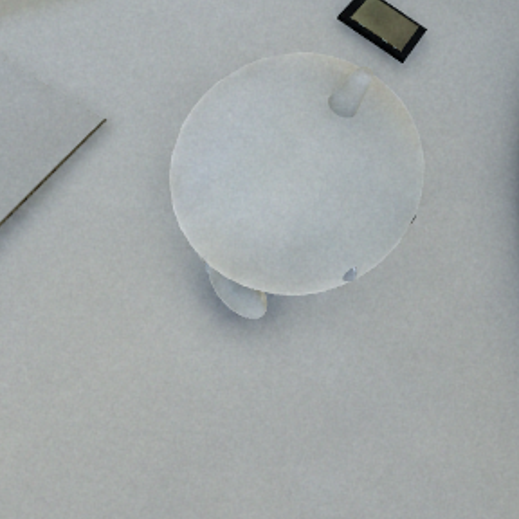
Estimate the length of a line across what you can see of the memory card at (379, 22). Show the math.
Real size ≈ 3.2 cm
Edge pixels: (349, 2), (415, 46)
Size in pixels = sqrt((415 - 349)^2 + (46 - 2)^2) = 79 px
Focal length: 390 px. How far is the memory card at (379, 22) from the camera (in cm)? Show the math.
Depth = focal length * real size / size in pixels = 390 * 3.2 / 79 = 15.8 cm
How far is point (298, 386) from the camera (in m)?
0.105
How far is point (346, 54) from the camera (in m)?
0.152
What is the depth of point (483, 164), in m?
0.145
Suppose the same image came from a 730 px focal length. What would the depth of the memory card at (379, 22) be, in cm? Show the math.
Depth = focal length * real size / size in pixels = 730 * 3.2 / 79 = 29.6 cm
